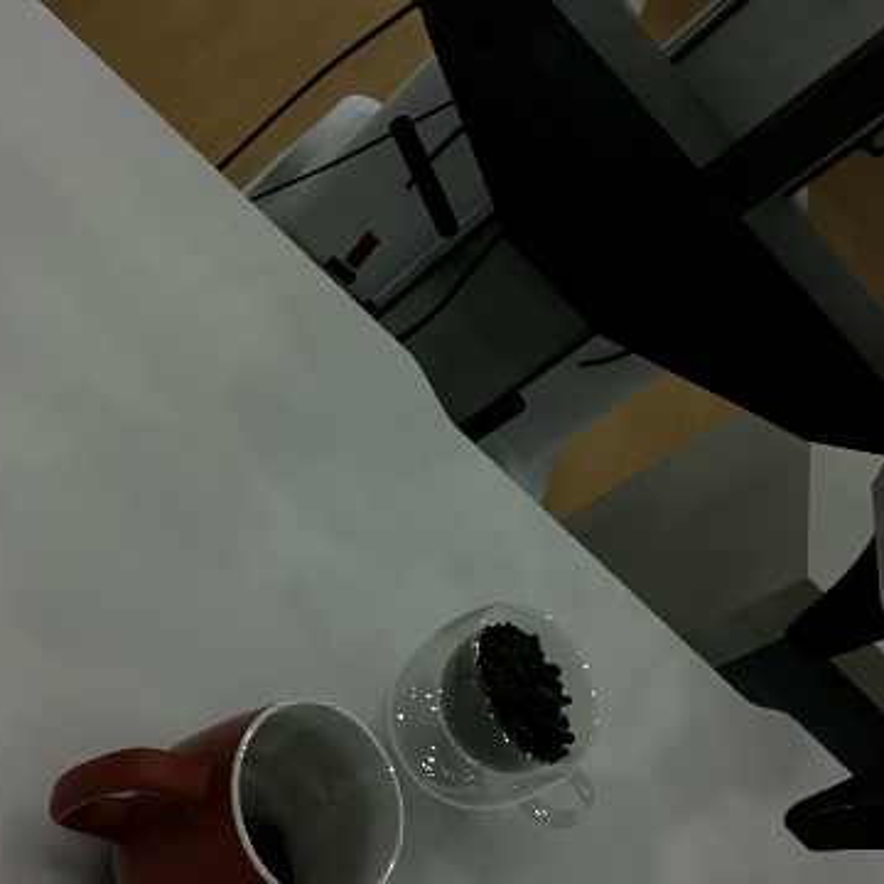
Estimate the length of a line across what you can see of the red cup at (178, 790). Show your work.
Actual span ~ 13.3 cm
Edges: (51, 790), (399, 790)
Span in pixels = 399 - 51 = 348 px
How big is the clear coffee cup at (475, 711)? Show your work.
Actual span ~ 10.8 cm
Edges: (388, 705), (598, 720)
Span in pixels = sqrt((598 - 388)**2 + (720 - 705)**2) = 211 px
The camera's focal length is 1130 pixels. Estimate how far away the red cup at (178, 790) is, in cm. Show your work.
Distance from the camera = focal length * actual span / span in pixels = 1130 * 13.3 / 348 = 43.2 cm
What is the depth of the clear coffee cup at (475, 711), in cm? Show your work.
Distance from the camera = focal length * actual span / span in pixels = 1130 * 10.8 / 211 = 57.8 cm
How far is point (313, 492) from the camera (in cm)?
63.7
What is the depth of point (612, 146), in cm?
88.0
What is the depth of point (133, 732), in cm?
48.9
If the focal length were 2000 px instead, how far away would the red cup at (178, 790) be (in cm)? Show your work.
Distance from the camera = focal length * actual span / span in pixels = 2000 * 13.3 / 348 = 76.4 cm
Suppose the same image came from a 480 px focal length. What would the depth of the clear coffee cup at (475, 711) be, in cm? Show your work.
Distance from the camera = focal length * actual span / span in pixels = 480 * 10.8 / 211 = 24.6 cm
